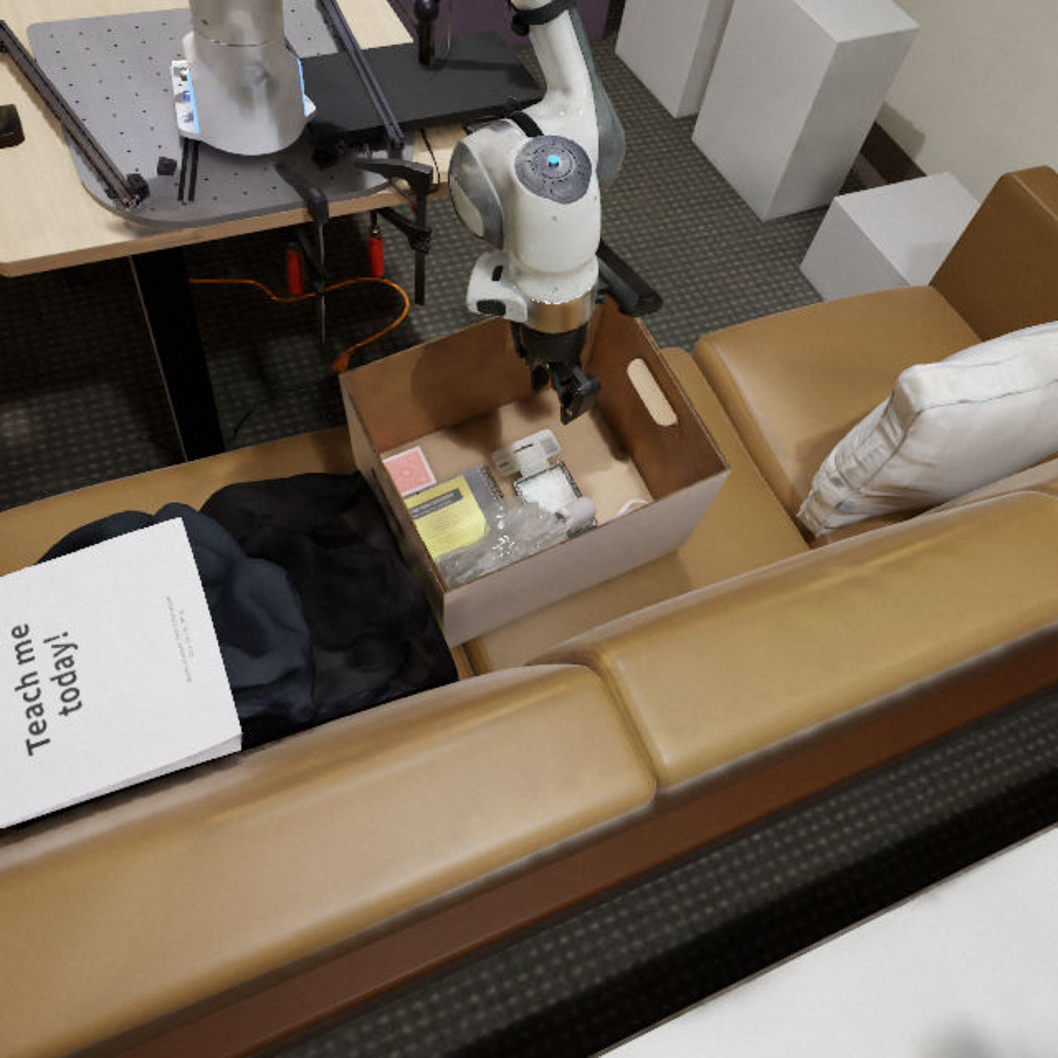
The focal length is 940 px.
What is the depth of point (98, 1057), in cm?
106.0
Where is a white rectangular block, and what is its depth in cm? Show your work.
Position in the image: (772, 141)
Edges: (717, 57), (869, 131)
Apparent size = √((869 - 717)² + (131 - 57)²) = 169 px
Physical size ≈ 45.3 cm
Distance from the camera = focal length × physical size / apparent size = 940 × 45.3 / 169 = 252.0 cm
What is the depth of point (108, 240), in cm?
118.1
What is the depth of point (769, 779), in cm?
140.5
